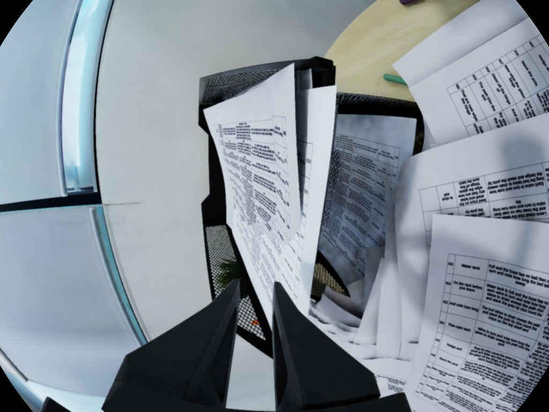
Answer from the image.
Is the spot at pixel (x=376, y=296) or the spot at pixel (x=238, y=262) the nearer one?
the spot at pixel (x=376, y=296)

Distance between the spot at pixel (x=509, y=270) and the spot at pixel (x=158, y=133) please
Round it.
about 62 cm

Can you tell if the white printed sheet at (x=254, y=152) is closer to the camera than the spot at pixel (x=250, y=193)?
yes

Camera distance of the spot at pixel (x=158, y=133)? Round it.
about 46 cm

